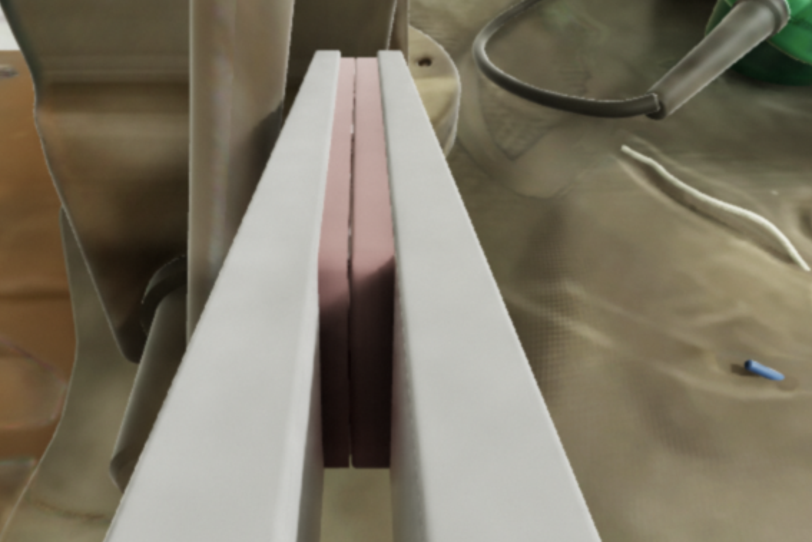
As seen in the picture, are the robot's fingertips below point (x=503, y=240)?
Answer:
No.
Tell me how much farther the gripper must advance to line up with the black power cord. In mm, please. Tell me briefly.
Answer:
113 mm from the fingertips.
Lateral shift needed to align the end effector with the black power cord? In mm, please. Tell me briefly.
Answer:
Estimate: 79 mm to the right.
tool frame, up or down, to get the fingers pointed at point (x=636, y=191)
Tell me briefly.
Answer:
Move down.
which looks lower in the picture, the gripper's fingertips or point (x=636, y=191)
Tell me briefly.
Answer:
Point (x=636, y=191) is lower in the picture.
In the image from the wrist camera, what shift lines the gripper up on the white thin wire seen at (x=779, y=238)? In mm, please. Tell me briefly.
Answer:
I'd say 158 mm to the right and 92 mm down.
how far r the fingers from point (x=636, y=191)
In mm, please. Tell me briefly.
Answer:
213 mm.
